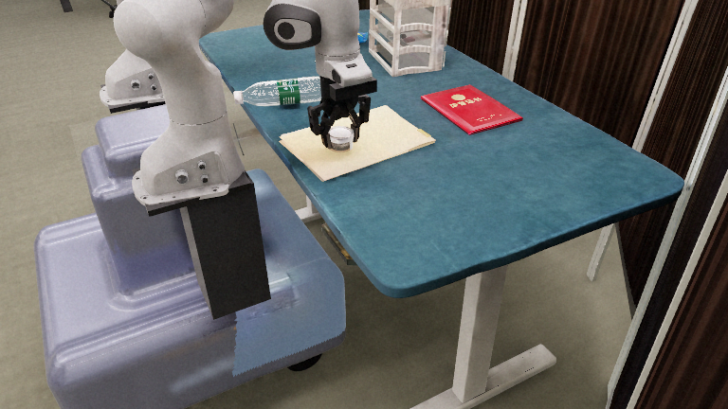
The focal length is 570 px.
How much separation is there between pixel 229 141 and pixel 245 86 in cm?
47.7

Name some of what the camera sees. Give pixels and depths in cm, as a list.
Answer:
- clear plastic bottle [296, 86]: 142.2 cm
- red certificate folder [470, 104]: 142.1 cm

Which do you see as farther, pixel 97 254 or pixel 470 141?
pixel 97 254

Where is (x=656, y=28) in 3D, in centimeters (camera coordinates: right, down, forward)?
(79.5, -47.8, 154.0)

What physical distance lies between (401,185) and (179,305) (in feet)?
2.062

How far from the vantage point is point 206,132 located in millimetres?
1072

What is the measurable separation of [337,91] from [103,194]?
1.887ft

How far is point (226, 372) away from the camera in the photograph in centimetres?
142.8

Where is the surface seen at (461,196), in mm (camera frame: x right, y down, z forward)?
(191, -16, 1112)

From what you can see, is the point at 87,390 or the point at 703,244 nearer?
the point at 703,244

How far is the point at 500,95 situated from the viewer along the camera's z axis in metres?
1.492

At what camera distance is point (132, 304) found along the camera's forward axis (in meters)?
1.373

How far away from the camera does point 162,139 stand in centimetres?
109.8

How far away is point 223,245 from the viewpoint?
120.7cm

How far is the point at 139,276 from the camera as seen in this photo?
1.375 m

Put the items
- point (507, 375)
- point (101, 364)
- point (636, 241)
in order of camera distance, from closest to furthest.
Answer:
point (101, 364), point (636, 241), point (507, 375)

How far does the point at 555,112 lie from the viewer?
1.407 metres

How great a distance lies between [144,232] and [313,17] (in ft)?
2.137
